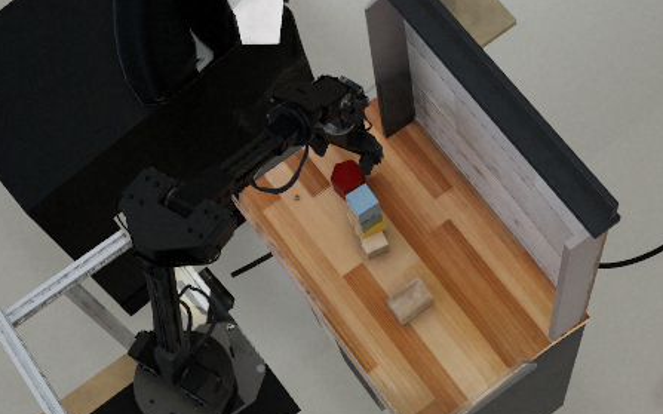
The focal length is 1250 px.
How far off is the wooden block at column 410, row 301 from whoever took this picture? Measure in m. -> 1.50 metres
How far off is point column 131, row 110 from whoever took this picture? Measure in m. -> 1.69 metres
How far off is point column 125, row 207 from whoever took this picture? Measure in m. -> 1.15 metres
How far off is point column 212, row 230 from whoever took this picture? Measure in m. -> 1.13 metres
How far off is point column 292, row 54 from whoever took this picture? Measure in m. -> 1.84 metres
